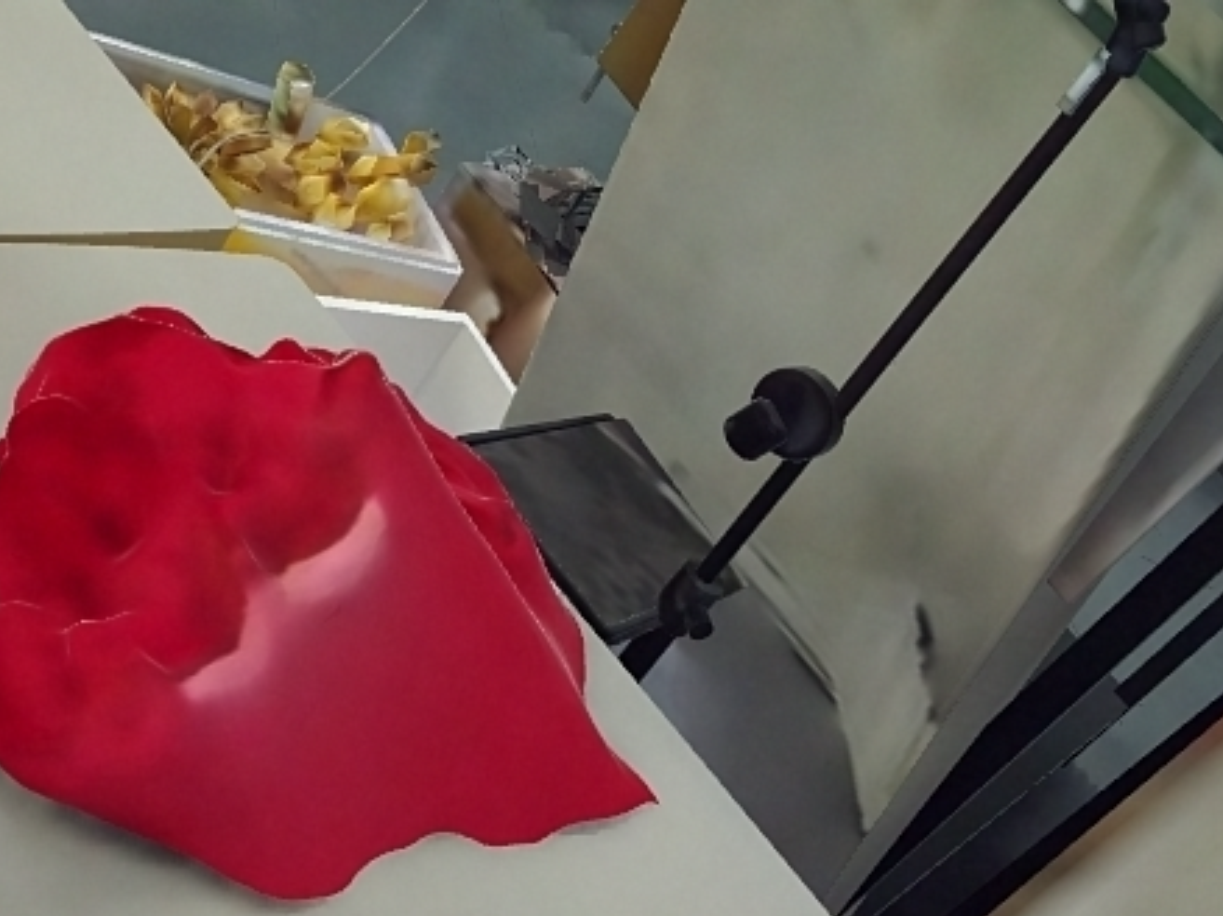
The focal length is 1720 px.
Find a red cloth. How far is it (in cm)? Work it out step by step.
Pixel: (152, 506)
Edges: (268, 895), (381, 365)
Size in the image = sqrt((381 - 268)^2 + (895 - 365)^2) = 542 px
True size: about 18.5 cm
Distance from the camera = focal length * true size / size in the image = 1720 * 18.5 / 542 = 58.7 cm
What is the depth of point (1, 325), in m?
0.645
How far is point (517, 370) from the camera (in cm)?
219.3
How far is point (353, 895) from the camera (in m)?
0.560
